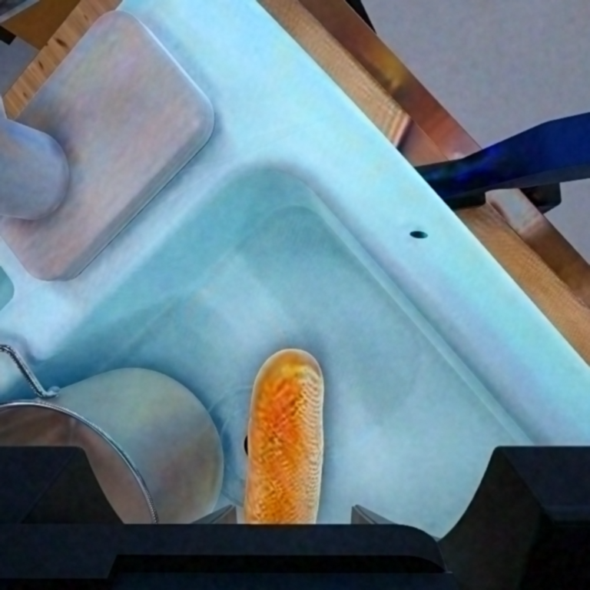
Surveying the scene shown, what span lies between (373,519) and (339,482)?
7.8cm

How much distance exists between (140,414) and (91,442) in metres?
0.08

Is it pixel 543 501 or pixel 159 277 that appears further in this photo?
pixel 159 277

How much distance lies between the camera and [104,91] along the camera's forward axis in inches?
5.18

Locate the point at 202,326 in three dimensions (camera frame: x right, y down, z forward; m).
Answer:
(-0.045, 0.015, 0.200)

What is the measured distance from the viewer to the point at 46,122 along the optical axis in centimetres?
13.7

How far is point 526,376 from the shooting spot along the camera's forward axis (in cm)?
11.6

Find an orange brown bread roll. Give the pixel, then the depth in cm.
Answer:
(288, 397), 16.5 cm

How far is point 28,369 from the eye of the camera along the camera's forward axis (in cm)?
15.0

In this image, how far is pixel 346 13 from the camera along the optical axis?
21.3 cm

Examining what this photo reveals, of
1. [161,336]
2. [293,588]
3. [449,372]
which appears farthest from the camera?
[161,336]

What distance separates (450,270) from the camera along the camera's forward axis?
0.392 ft

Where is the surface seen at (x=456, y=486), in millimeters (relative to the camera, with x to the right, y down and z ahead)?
(70, 83, 178)

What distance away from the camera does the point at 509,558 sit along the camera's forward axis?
0.05 m

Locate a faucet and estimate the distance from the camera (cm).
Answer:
(101, 111), 13.2 cm

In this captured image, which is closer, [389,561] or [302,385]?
[389,561]

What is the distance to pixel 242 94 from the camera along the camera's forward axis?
5.13 inches

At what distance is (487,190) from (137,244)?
0.14m

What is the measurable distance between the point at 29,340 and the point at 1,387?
0.02 metres
